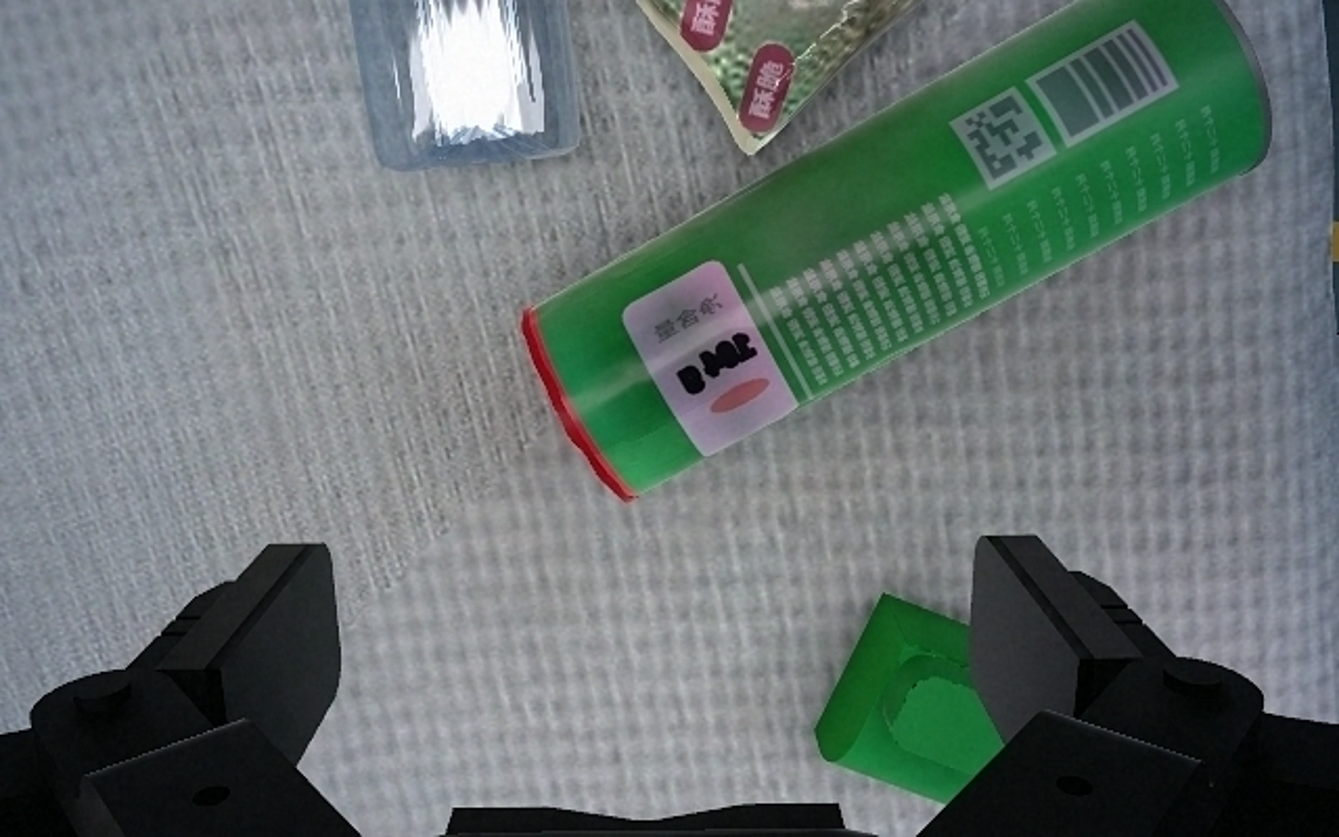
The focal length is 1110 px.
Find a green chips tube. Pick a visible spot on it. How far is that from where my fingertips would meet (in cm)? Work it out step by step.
Where the fingertips would meet: at (653, 587), depth ≈ 15.5 cm
Green chips tube: at (984, 193), depth ≈ 28.9 cm
Ahead = object depth - fingertip depth = 28.9 - 15.5 = 13.4 cm
Right of the fingertips ≈ 8.4 cm
Down from the fingertips ≈ -8.2 cm
Distance = sqrt(ahead^2 + right^2 + down^2) = sqrt(13.4^2 + 8.4^2 + (-8.2)^2) = 17.8 cm
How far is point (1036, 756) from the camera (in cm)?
8.3
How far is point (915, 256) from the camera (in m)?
0.29
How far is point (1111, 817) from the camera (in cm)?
7.6
